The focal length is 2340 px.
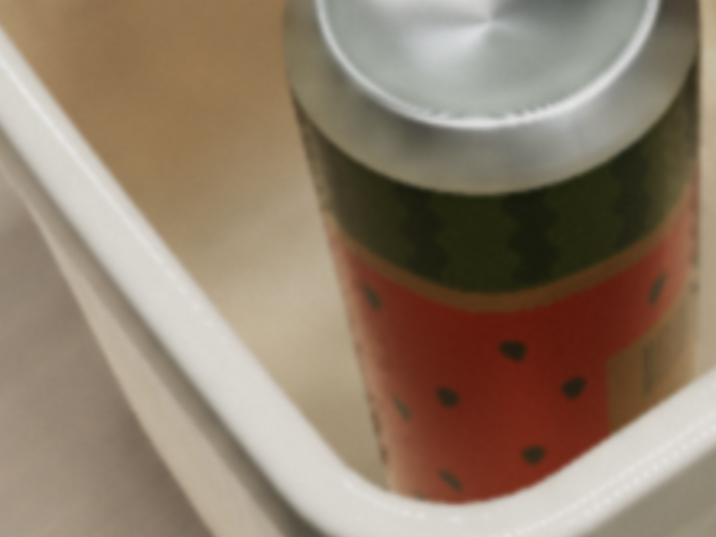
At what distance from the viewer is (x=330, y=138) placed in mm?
304

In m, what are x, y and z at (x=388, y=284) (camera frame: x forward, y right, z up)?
(0.327, 0.004, -0.002)

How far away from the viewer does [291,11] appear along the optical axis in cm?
31.2

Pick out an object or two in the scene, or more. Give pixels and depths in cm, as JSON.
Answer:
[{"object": "red soda can", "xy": [554, 1], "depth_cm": 31.1}]

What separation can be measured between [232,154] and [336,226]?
0.375ft

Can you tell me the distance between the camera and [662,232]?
32.4 cm

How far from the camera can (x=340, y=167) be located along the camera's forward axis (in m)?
0.31

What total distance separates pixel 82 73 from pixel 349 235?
0.305ft

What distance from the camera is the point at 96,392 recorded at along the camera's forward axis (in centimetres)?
45.5

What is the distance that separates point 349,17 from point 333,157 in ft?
0.06

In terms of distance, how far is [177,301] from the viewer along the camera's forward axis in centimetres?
28.8

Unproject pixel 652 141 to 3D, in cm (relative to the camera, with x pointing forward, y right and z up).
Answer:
(30.2, 3.8, 1.6)

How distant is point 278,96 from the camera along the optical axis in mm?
437

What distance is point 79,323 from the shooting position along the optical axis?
463mm
